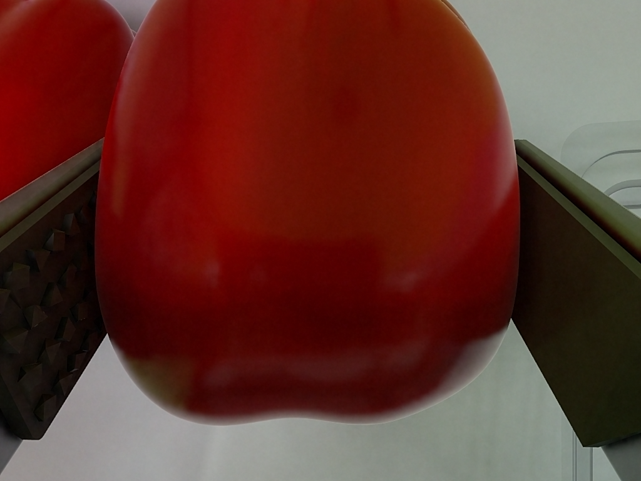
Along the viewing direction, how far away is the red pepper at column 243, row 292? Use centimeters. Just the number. 5.1
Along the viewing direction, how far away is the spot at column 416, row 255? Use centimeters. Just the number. 5.2
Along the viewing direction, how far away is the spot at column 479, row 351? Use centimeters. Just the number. 6.0
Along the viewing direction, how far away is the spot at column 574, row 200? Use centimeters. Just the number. 6.2
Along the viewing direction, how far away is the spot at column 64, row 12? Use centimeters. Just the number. 11.6
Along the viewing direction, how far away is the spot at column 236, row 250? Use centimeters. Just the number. 5.1
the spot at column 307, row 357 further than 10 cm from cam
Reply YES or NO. NO
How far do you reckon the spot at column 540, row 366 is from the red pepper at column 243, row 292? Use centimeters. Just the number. 4.8
